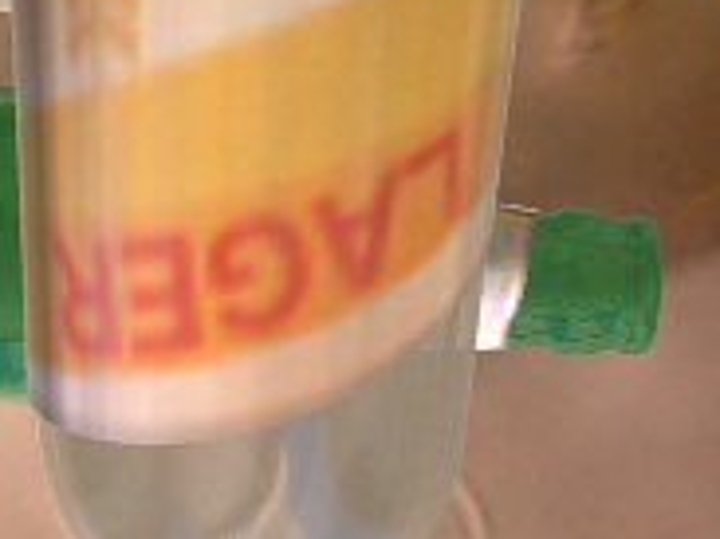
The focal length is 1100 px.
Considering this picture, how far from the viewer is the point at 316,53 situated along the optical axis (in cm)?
12.7

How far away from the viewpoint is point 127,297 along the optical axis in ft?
0.47

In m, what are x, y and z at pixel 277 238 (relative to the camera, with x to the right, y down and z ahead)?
(-0.010, -0.004, 0.136)

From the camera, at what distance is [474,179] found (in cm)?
15.0

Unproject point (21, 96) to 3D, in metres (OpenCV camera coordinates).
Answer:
(-0.046, -0.024, 0.146)

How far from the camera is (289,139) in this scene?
131mm

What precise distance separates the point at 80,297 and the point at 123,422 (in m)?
0.02

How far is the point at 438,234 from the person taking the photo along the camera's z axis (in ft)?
0.48

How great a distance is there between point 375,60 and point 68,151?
41 mm

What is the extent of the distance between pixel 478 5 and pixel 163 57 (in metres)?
0.04

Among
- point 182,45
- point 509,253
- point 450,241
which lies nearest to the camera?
point 182,45

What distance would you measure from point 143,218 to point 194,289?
0.01m

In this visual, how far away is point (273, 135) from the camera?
0.13 meters

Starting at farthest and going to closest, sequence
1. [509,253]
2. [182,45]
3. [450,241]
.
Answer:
[509,253]
[450,241]
[182,45]

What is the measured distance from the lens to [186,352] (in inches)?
5.61

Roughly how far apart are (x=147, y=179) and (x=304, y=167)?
0.77 inches

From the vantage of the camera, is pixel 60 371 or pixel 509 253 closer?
pixel 60 371

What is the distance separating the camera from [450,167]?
0.14 metres

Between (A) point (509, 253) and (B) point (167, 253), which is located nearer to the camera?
(B) point (167, 253)

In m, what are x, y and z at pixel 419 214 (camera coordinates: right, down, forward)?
(0.007, -0.007, 0.143)

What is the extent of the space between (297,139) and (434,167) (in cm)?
2.0

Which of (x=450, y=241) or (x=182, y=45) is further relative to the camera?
(x=450, y=241)

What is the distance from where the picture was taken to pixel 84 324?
147mm
